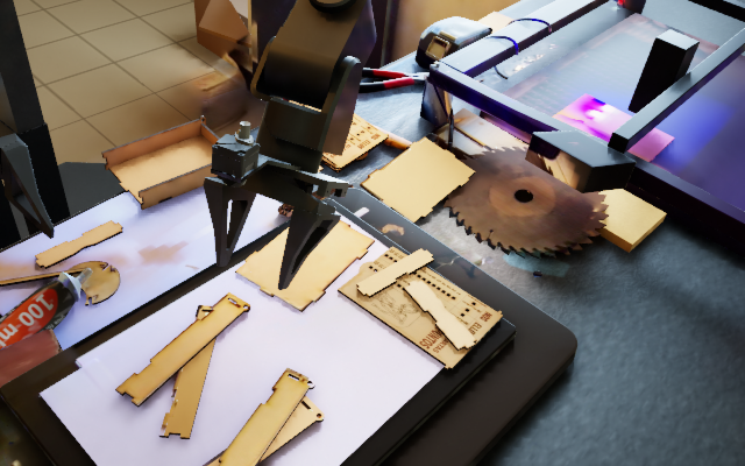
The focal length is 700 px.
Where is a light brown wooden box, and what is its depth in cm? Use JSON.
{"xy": [178, 150], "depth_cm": 84.3}
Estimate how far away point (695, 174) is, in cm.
87.9
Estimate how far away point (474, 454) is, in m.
0.560
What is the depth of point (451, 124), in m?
0.913
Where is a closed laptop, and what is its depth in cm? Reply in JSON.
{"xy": [36, 422], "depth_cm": 53.3}
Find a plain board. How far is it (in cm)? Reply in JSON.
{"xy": [439, 169], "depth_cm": 84.2}
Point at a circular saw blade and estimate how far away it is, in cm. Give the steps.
Position in the image: (480, 207)
Opposite edges: (472, 174), (580, 243)
Apparent size = √((580 - 472)² + (243 - 174)²) = 128 px
Real size ≈ 15.5 cm
Depth = focal length · real size / apparent size = 700 · 15.5 / 128 = 84.8 cm
